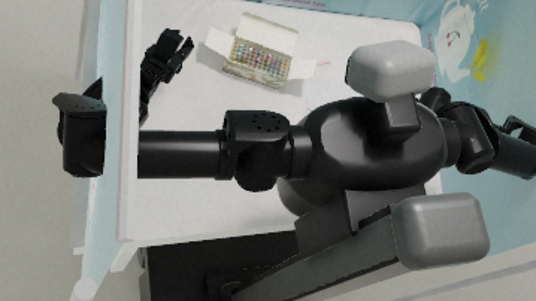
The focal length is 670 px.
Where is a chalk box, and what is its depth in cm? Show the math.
Location: (224, 45)
Edge pixels: (209, 32), (314, 68)
Size in pixels = sqrt((314 - 209)^2 + (68 - 32)^2) = 111 px
Real size: about 30.7 cm
Distance = focal length * real size / size in pixels = 670 * 30.7 / 111 = 185.3 cm
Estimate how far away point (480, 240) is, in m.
1.074
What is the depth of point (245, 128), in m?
1.162
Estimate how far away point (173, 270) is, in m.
2.067
